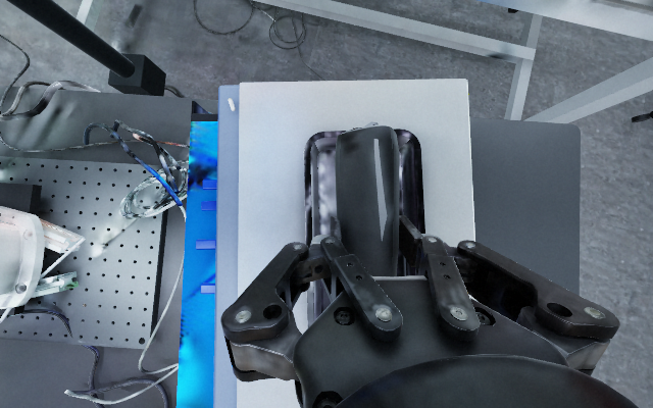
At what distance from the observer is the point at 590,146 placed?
3.682 feet

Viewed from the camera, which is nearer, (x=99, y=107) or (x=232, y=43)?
(x=99, y=107)

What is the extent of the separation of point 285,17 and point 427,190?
143.1 centimetres

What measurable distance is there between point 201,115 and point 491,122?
18.55 inches

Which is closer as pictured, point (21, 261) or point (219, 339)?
point (219, 339)

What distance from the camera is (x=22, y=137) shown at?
0.38 m

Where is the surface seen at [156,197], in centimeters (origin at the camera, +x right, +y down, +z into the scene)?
(-28.9, -1.1, 36.0)

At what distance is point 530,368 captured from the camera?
3.6cm

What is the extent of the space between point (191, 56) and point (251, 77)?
1.170 ft

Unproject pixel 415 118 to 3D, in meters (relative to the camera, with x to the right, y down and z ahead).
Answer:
(0.103, -0.098, 0.244)

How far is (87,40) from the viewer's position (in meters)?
0.30

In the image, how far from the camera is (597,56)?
115.3 centimetres

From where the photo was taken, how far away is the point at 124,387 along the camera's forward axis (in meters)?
0.36

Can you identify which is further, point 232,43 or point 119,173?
point 232,43

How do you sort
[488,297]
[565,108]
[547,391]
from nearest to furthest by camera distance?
[547,391], [488,297], [565,108]

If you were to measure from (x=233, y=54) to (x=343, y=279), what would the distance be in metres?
1.48

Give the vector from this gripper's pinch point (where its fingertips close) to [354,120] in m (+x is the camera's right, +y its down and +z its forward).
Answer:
(0.001, -0.114, 0.073)

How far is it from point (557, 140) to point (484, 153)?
0.13 meters

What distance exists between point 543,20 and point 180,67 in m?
2.02

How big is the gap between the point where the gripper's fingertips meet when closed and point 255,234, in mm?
131

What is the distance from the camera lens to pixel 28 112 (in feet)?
1.17

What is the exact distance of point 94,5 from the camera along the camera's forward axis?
98.6 centimetres

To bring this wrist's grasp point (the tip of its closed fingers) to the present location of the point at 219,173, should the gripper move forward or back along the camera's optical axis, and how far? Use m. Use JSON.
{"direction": "forward", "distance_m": 0.077}

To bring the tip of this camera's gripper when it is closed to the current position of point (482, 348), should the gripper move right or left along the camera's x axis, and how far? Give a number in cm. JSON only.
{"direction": "right", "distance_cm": 1.7}

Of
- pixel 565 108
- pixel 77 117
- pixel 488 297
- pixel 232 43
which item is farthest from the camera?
pixel 232 43

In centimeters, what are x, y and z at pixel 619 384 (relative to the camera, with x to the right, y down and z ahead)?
(145.1, 89.1, 104.8)

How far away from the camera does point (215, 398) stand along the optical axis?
0.771 feet
